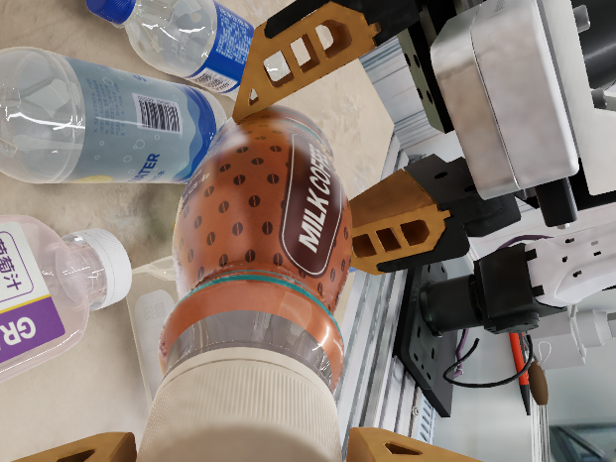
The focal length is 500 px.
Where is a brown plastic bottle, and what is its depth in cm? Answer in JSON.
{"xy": [233, 288], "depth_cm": 10.0}
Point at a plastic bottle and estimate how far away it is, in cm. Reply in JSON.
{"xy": [5, 310], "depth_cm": 19.9}
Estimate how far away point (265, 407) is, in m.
0.076
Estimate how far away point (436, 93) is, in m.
0.210
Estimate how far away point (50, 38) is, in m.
0.294
